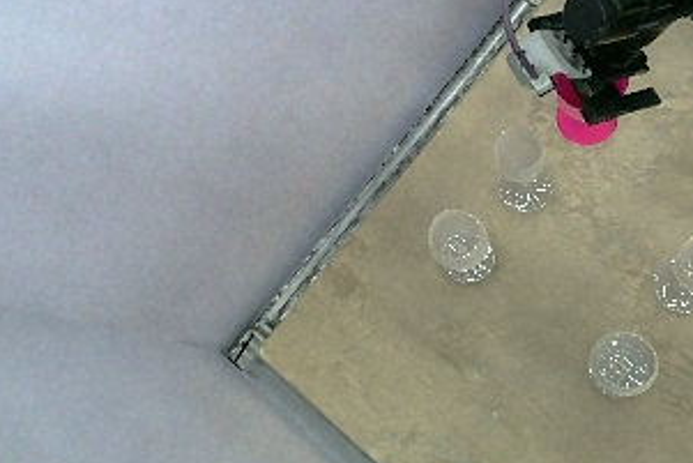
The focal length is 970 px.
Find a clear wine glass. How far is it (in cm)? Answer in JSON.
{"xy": [463, 259], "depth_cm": 111.4}
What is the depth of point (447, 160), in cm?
132.3
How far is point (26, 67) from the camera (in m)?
0.680
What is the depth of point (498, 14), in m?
1.395
